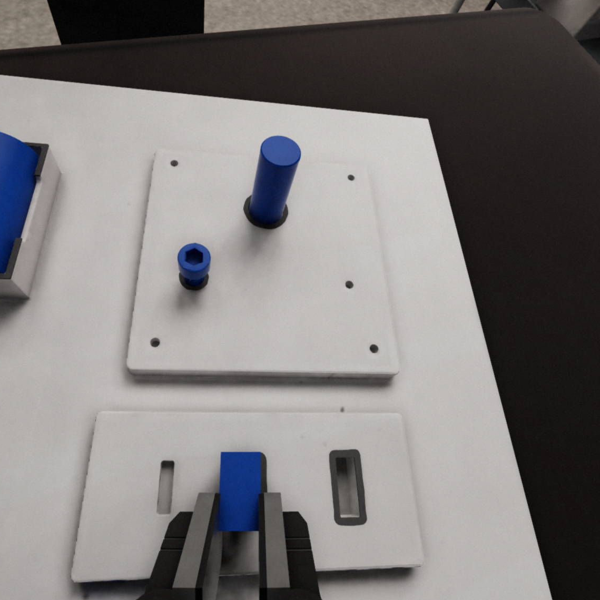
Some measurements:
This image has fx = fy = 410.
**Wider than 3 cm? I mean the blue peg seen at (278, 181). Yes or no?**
No

